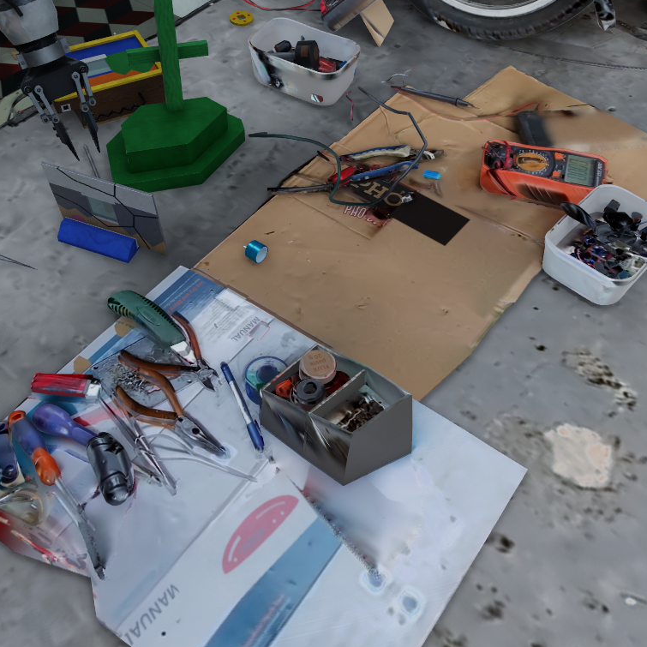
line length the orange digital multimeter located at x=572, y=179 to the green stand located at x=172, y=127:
23.2 inches
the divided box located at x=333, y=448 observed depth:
34.3 inches
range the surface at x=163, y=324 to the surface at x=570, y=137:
29.0 inches
